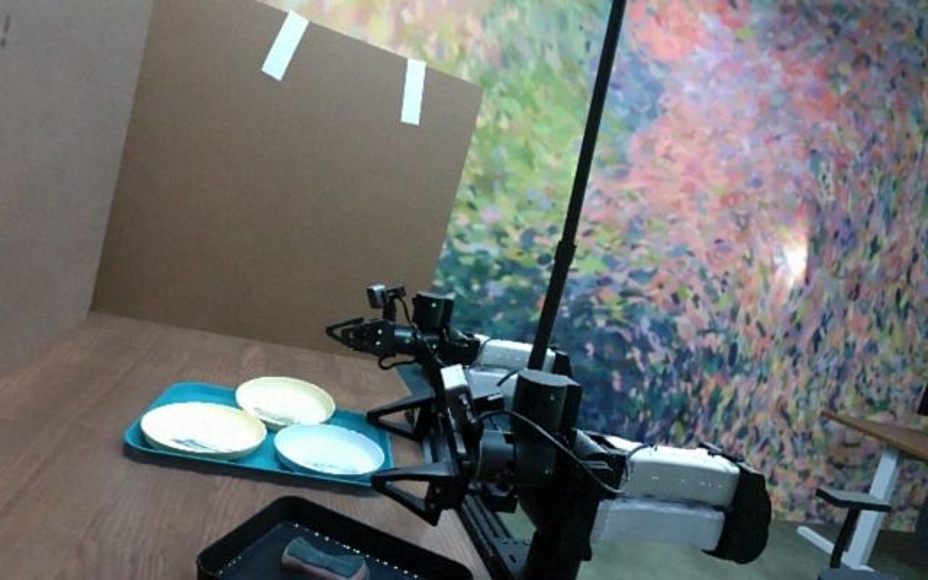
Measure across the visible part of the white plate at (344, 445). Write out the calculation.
True size ≈ 18.5 cm
Edges: (274, 443), (383, 459)
Apparent size = √((383 - 274)² + (459 - 443)²) = 110 px
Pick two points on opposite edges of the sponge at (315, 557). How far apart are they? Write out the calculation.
True size ≈ 9.5 cm
Edges: (284, 552), (365, 567)
Apparent size = √((365 - 284)² + (567 - 552)²) = 82 px
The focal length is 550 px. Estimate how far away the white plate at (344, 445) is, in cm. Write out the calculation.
Distance = focal length × true size / apparent size = 550 × 18.5 / 110 = 92.5 cm
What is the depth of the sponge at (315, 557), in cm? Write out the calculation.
Distance = focal length × true size / apparent size = 550 × 9.5 / 82 = 63.7 cm
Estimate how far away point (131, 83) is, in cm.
124.1
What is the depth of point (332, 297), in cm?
157.5
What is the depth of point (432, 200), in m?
1.617
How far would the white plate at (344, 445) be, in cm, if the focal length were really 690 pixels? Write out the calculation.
Distance = focal length × true size / apparent size = 690 × 18.5 / 110 = 116.0 cm
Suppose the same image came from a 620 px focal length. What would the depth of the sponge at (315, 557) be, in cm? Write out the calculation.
Distance = focal length × true size / apparent size = 620 × 9.5 / 82 = 71.8 cm
